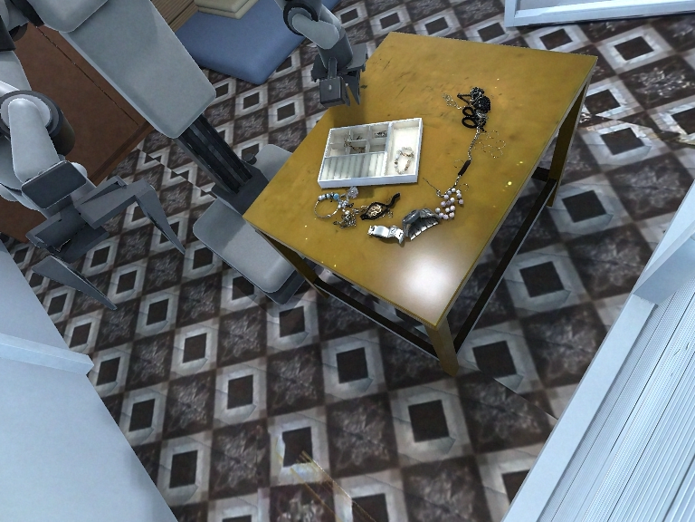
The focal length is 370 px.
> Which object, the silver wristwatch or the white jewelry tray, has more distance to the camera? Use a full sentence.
When the silver wristwatch and the white jewelry tray are compared by camera distance, the farther is the white jewelry tray.
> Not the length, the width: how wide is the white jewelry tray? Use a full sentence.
The width of the white jewelry tray is about 22.2 centimeters.
